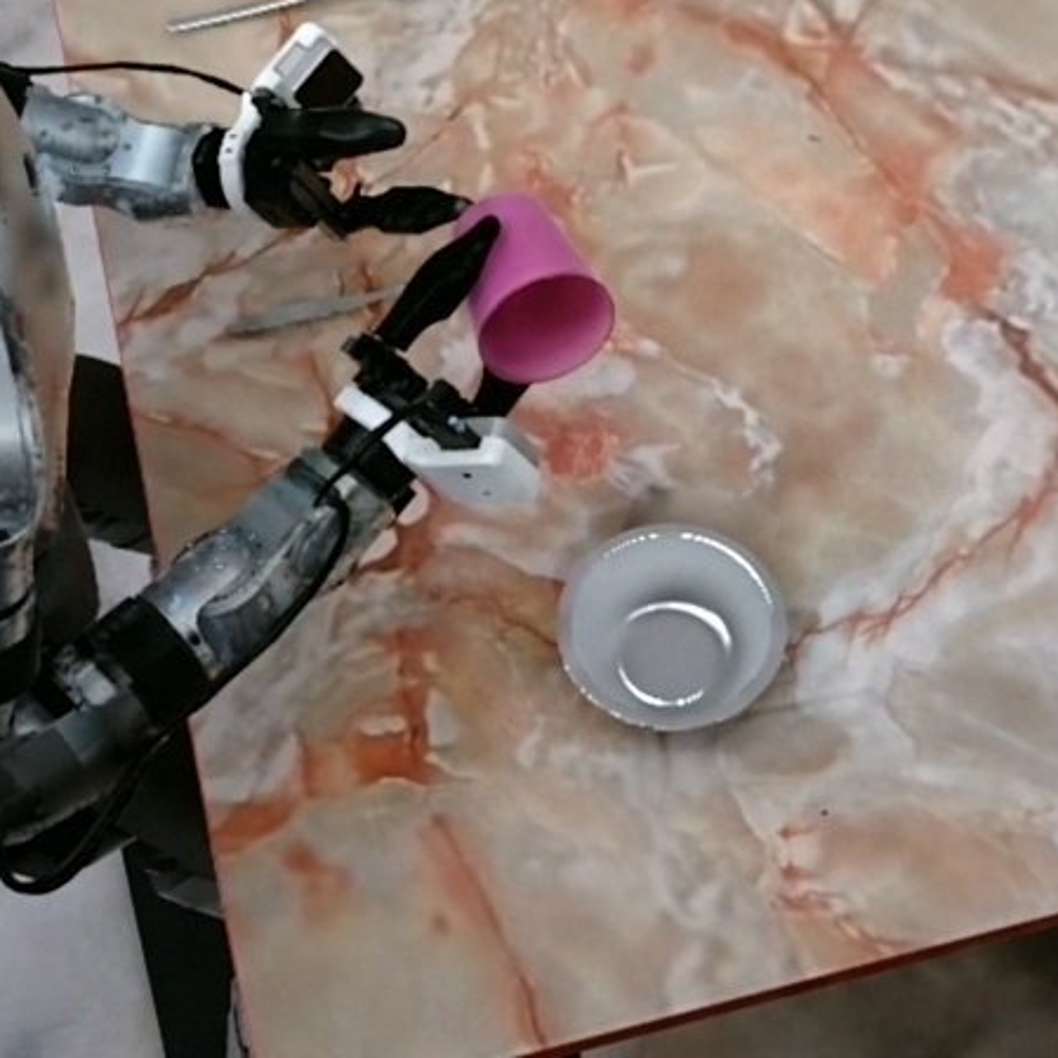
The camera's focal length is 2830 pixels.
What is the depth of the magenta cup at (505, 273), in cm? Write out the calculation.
Real size ≈ 10.2 cm
Edges: (461, 215), (577, 369)
Apparent size = sqrt((577 - 461)^2 + (369 - 215)^2) = 193 px
Distance = focal length * real size / apparent size = 2830 * 10.2 / 193 = 149.6 cm
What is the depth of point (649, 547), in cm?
159.3
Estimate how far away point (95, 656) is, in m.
1.38
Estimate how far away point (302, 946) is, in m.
1.48
